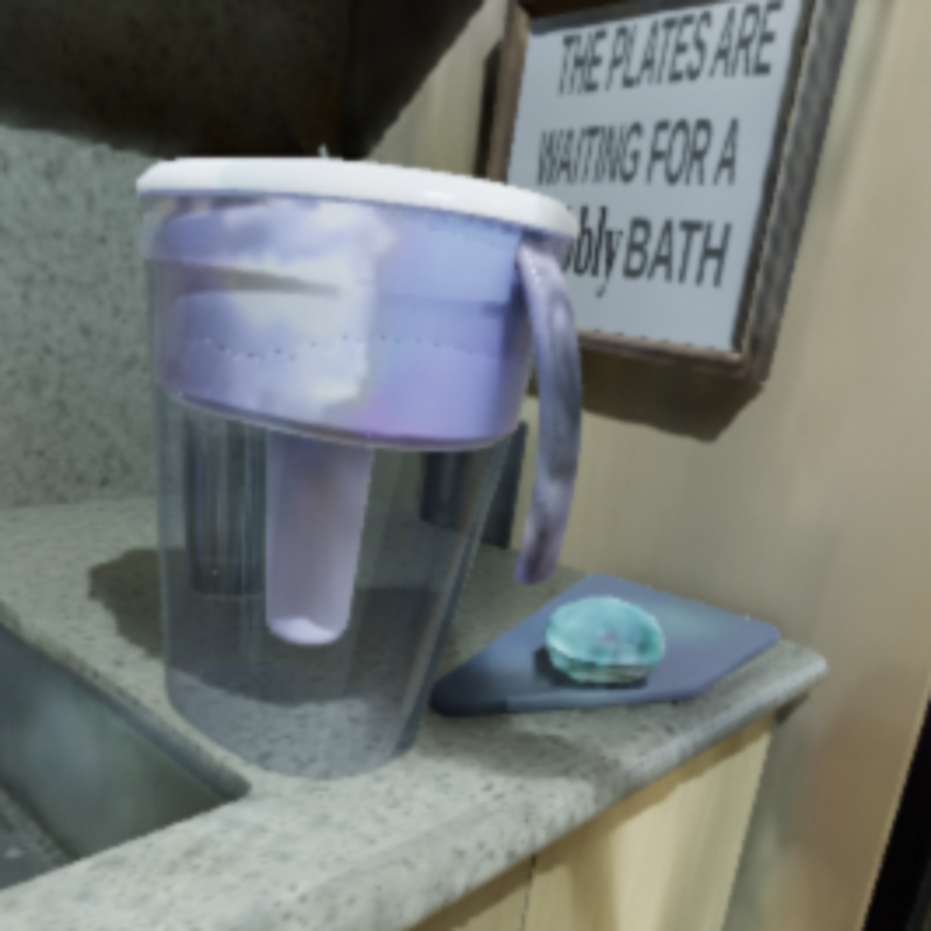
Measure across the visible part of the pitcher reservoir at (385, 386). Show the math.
Real size ≈ 15.6 cm
Endpoints: (164, 355), (520, 406)
Size in pixels = √((520 − 164)² + (406 − 355)²) = 360 px
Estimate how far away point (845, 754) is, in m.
0.675
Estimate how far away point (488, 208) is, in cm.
31.4
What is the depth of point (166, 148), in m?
0.809
